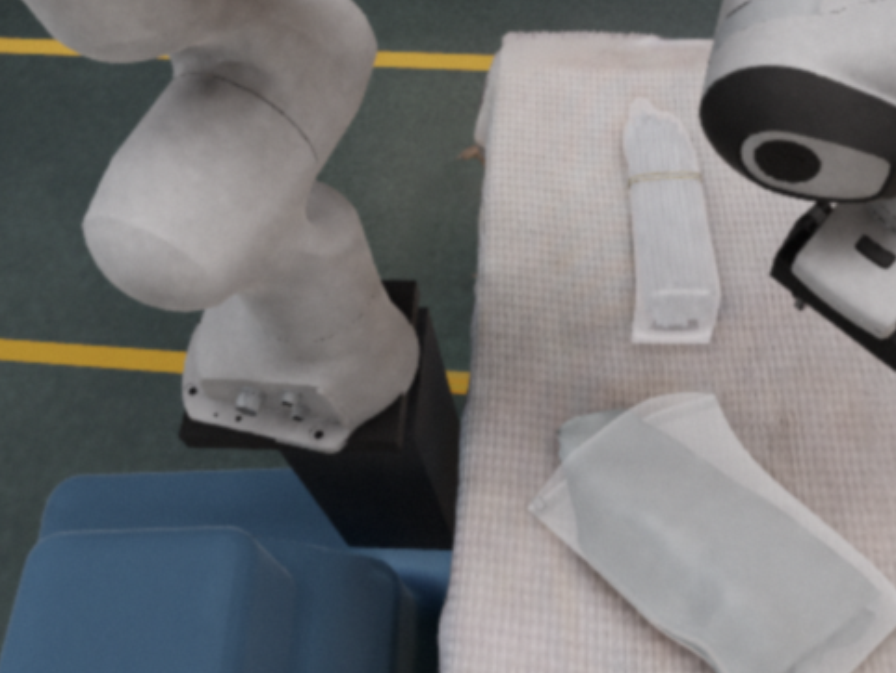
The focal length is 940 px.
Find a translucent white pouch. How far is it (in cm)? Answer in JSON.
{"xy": [822, 607], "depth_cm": 71.3}
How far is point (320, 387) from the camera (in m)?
0.79
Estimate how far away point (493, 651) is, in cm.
77.1
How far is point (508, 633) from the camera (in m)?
0.78
